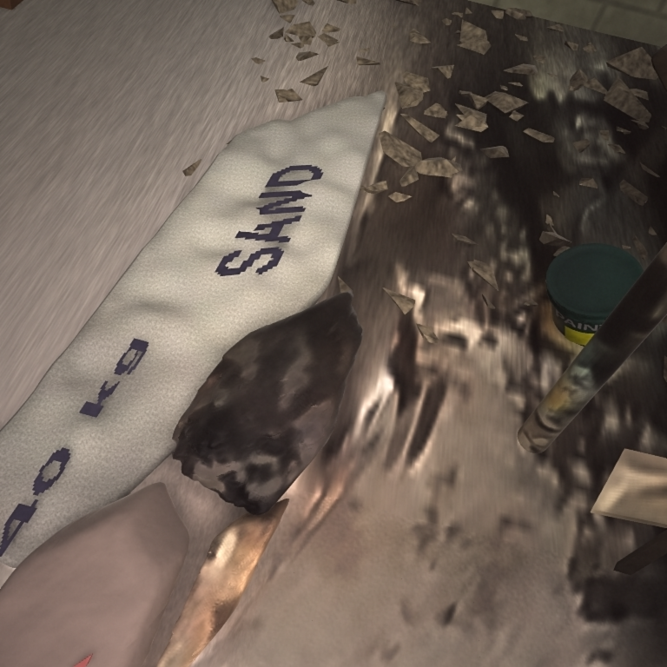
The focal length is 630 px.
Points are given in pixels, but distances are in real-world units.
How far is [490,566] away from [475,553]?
3.0 cm

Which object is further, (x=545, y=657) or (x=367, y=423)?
(x=367, y=423)

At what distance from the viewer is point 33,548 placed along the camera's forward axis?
878mm

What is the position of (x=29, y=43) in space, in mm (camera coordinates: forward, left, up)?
(1694, 825, 785)

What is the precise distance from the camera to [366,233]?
1475 mm

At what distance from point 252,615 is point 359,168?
1.06m

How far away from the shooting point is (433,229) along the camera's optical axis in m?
1.53

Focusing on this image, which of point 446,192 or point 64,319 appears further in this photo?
point 446,192

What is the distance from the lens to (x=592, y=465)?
1.18m

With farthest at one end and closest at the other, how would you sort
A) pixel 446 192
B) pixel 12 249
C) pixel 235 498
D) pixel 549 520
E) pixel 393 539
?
pixel 446 192 → pixel 12 249 → pixel 549 520 → pixel 393 539 → pixel 235 498

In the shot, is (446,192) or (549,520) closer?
(549,520)

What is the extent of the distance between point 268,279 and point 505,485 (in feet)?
1.97

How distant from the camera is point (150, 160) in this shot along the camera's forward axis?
1.49 m

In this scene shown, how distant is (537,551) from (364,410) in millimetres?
378

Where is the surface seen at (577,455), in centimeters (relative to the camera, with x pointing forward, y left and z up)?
(118.7, -46.2, -23.2)

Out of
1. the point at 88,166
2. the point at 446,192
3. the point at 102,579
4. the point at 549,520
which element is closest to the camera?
the point at 102,579

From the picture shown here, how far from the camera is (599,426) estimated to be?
4.060 feet

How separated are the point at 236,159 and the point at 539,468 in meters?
0.96

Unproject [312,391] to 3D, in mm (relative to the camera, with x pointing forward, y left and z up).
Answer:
(996, 34, -92)

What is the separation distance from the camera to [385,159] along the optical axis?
167.4 cm

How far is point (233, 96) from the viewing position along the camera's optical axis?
5.637ft

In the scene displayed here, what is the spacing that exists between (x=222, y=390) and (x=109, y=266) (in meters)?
0.46

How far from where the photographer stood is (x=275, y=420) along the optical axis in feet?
3.07
